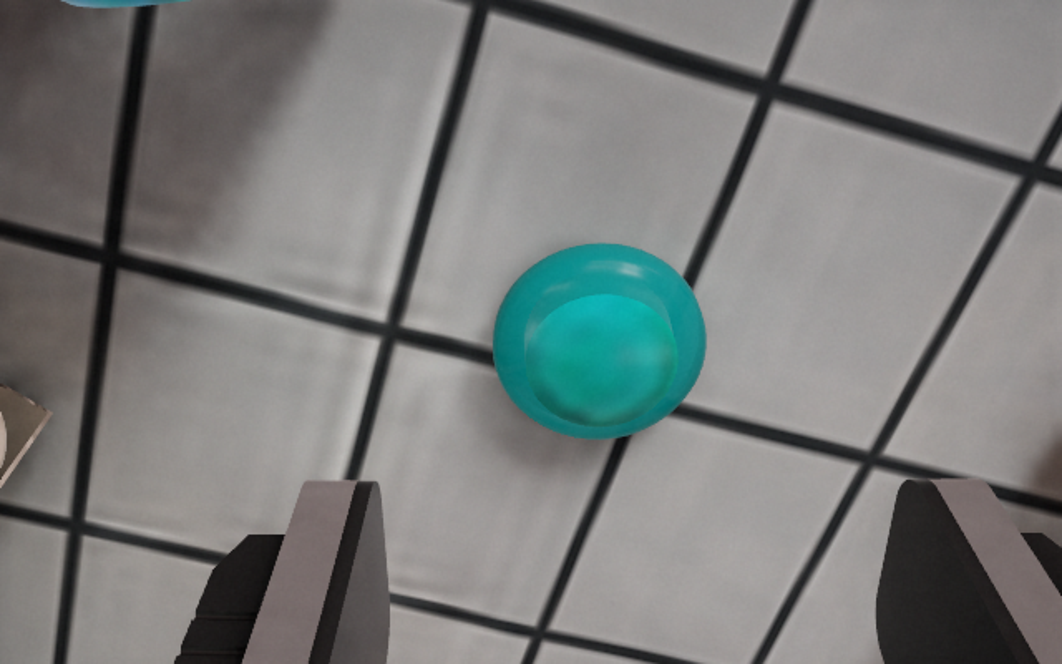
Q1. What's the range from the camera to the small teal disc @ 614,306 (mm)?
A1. The small teal disc @ 614,306 is at a depth of 137 millimetres.

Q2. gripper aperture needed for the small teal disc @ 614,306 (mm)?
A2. The breadth of the small teal disc @ 614,306 is about 29 millimetres.

